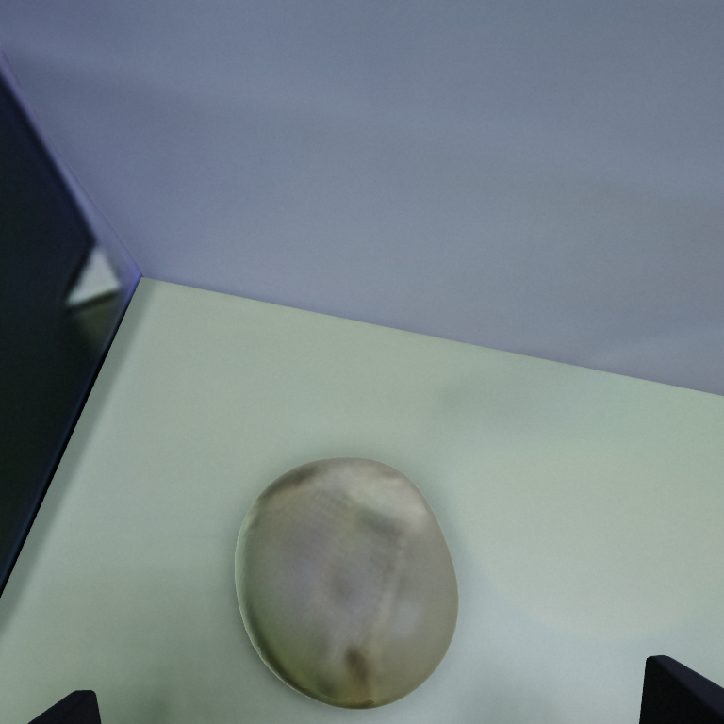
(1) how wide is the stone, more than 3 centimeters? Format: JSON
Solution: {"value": true}
